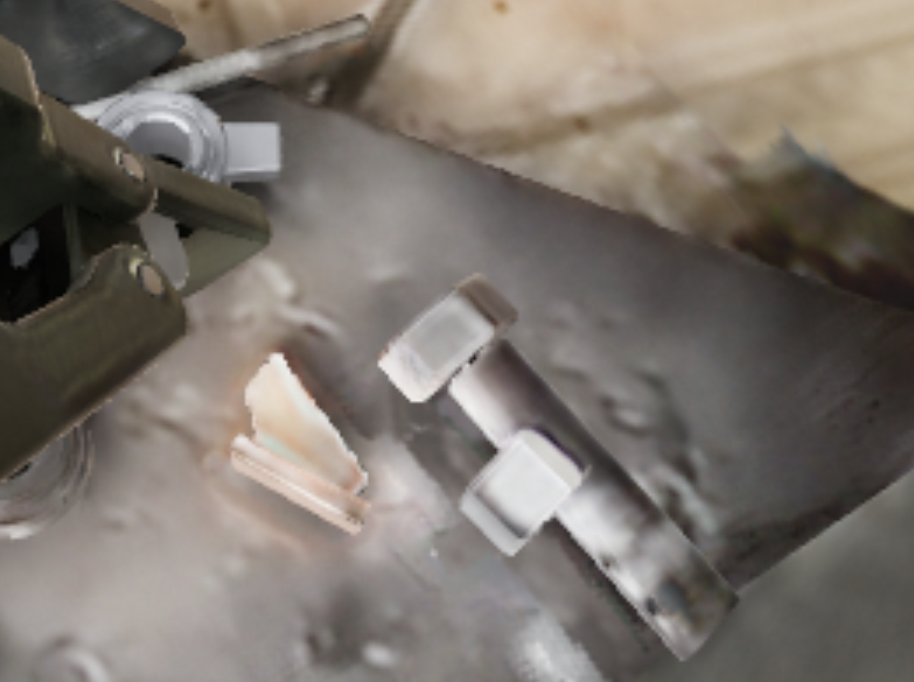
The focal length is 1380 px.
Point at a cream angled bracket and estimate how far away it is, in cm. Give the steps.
Location: (323, 487)
Opposite edges: (245, 393), (343, 528)
Apparent size = sqrt((343 - 245)**2 + (528 - 393)**2) = 167 px
Real size ~ 2.5 cm
Distance = focal length * real size / apparent size = 1380 * 2.5 / 167 = 20.7 cm
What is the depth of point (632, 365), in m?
0.22
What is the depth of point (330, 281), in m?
0.23
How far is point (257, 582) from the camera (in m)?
0.20
